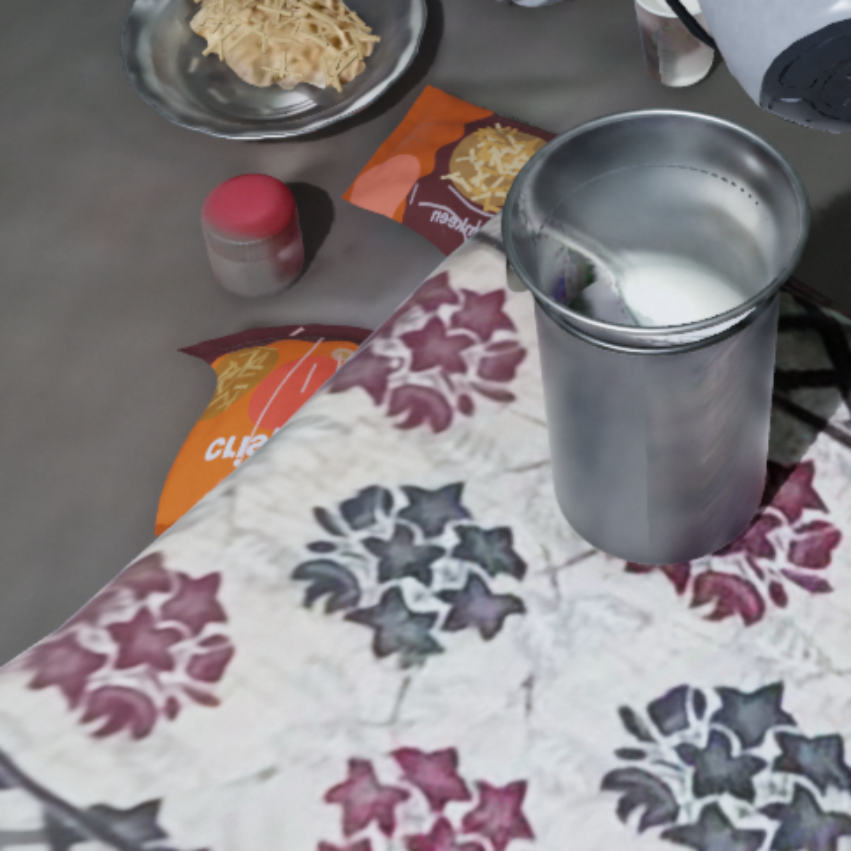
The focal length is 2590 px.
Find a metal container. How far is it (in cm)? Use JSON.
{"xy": [640, 438], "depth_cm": 104.8}
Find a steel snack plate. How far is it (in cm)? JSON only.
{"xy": [232, 113], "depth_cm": 153.8}
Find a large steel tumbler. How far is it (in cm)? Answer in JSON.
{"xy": [595, 257], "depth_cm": 108.5}
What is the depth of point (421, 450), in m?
1.185
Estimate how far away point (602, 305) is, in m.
1.087
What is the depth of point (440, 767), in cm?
108.7
